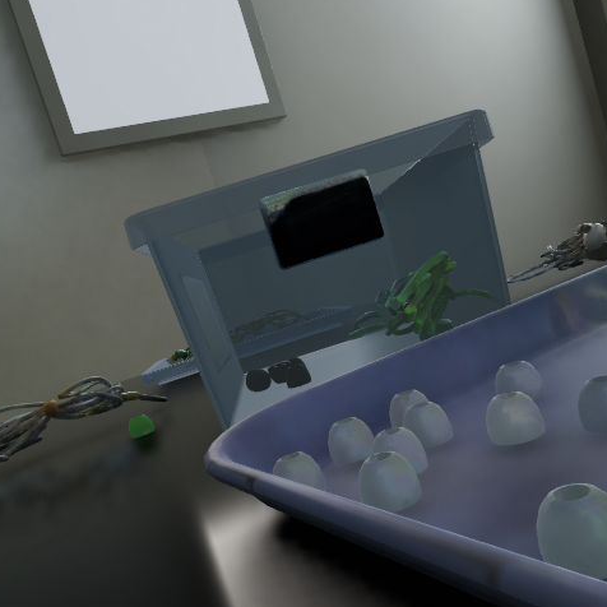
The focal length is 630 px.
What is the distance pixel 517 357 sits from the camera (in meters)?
0.181

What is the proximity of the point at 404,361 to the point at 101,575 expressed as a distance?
0.301 ft

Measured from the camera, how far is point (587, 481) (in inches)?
3.67

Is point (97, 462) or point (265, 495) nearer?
point (265, 495)

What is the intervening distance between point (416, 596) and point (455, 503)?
2.3 centimetres

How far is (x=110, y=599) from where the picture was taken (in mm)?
110

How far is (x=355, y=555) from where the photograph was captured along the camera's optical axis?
0.097 metres

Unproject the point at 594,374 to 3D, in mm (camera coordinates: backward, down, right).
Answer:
(-147, 17, 69)

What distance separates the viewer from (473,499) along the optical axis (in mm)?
100

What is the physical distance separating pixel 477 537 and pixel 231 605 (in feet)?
0.127

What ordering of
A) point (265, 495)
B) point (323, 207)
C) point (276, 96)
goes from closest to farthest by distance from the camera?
point (265, 495) < point (323, 207) < point (276, 96)

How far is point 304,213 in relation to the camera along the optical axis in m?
0.190

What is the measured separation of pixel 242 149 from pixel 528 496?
6.374ft

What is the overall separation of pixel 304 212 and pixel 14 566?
4.78 inches

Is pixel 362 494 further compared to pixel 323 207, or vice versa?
pixel 323 207

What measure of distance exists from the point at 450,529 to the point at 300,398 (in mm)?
69

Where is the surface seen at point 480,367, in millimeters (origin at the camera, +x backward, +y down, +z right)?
(-176, 18, 50)

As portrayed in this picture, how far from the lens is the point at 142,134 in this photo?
1806 mm

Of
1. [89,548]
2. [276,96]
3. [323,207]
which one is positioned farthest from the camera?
[276,96]

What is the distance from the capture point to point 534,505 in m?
0.091

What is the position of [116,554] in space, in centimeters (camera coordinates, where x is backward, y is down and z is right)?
(-13.3, 5.4, -4.0)

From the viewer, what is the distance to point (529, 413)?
115 mm

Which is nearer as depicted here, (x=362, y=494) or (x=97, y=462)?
(x=362, y=494)
